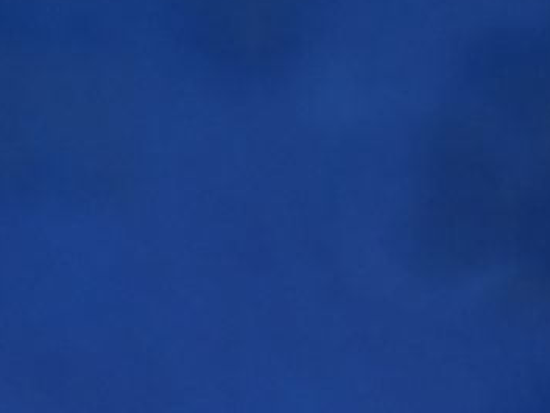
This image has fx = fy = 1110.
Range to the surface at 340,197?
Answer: 14.6 centimeters.
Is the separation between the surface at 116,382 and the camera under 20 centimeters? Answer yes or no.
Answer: Yes.
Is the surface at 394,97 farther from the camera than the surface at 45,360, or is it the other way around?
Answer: The surface at 45,360.
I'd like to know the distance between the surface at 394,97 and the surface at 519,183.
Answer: 1.9 centimeters.
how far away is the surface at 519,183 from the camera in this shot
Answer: 13.8 centimeters.
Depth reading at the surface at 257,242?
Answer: 15.2 centimeters.
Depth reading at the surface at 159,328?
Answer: 16.1 centimeters.
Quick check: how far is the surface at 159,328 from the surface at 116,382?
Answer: 1.2 centimeters.
